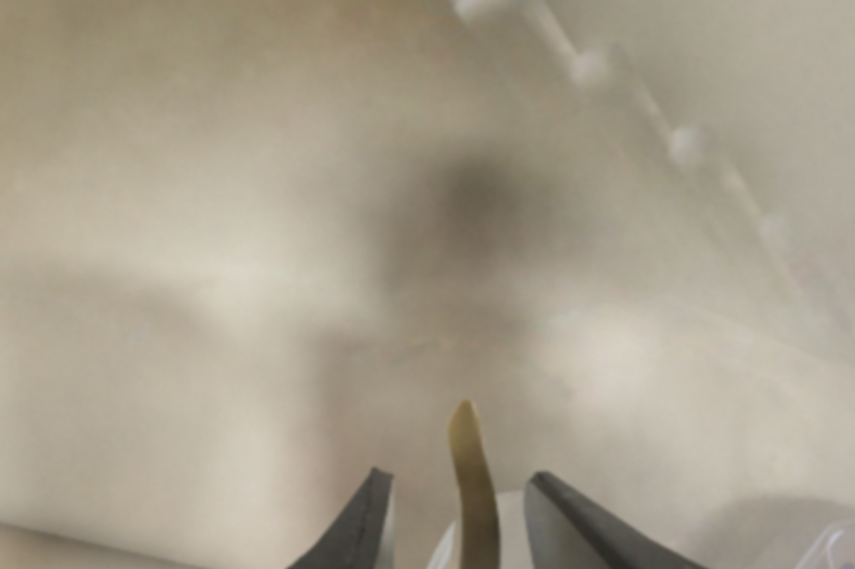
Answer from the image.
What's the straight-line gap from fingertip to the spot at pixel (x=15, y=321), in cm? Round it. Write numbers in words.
fourteen centimetres
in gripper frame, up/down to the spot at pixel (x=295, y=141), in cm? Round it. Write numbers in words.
five centimetres up
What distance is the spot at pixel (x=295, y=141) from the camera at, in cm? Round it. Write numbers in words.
thirteen centimetres
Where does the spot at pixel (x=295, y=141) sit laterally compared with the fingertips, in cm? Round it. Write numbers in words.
four centimetres to the left
